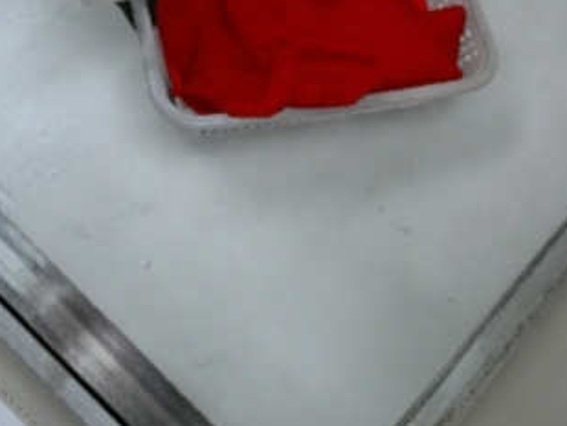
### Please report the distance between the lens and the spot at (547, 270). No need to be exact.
About 0.84 meters.

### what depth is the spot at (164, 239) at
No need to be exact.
Somewhere near 0.77 meters.

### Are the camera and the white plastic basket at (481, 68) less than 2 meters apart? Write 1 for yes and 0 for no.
1

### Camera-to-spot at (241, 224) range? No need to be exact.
I'd say 0.78 meters.

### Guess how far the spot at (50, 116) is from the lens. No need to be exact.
I'd say 0.78 meters.

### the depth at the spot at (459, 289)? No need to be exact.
Close to 0.80 meters.

